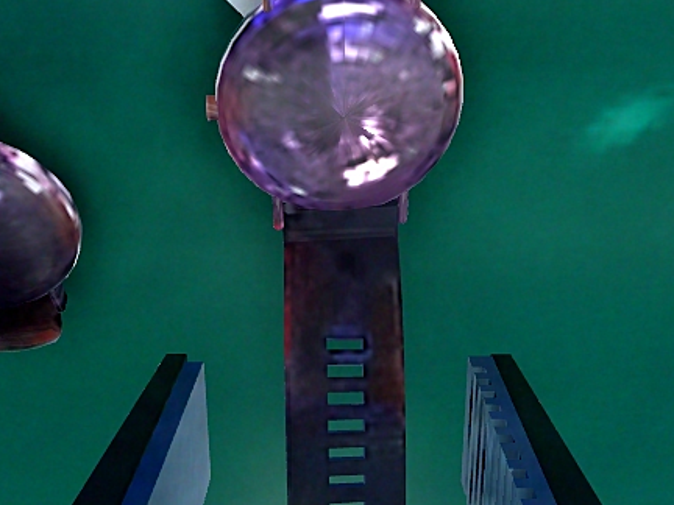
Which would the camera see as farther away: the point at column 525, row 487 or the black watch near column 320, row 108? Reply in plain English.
Probably the black watch near column 320, row 108.
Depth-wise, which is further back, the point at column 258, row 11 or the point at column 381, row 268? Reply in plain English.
Looks like the point at column 381, row 268.
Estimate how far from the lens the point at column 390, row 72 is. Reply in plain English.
It's 12.9 centimetres away.
